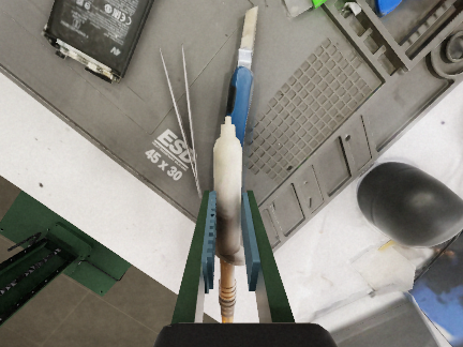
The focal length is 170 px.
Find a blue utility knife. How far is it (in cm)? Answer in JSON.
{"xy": [238, 88], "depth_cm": 14.2}
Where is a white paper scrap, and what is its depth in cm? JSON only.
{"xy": [375, 268], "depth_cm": 19.4}
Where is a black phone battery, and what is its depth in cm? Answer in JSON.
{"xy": [108, 31], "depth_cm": 13.8}
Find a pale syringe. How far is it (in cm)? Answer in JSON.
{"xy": [227, 291], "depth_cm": 11.8}
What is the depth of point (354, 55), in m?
0.151
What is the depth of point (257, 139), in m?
0.166
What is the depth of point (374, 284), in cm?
20.1
